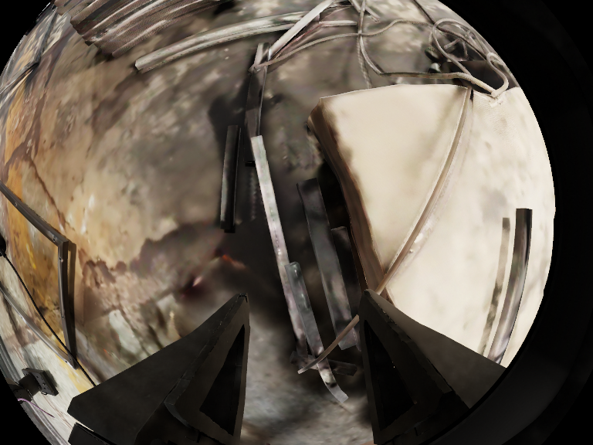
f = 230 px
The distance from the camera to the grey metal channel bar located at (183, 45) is 26.8 cm.
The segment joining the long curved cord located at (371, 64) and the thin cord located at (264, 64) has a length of 16.3 cm.
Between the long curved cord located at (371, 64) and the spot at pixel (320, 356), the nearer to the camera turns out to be the spot at pixel (320, 356).
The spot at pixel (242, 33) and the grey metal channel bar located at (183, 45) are 10.2 cm apart.
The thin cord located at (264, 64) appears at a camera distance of 27.8 cm.
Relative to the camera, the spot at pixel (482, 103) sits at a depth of 18.1 cm.
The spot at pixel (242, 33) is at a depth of 28.4 cm.
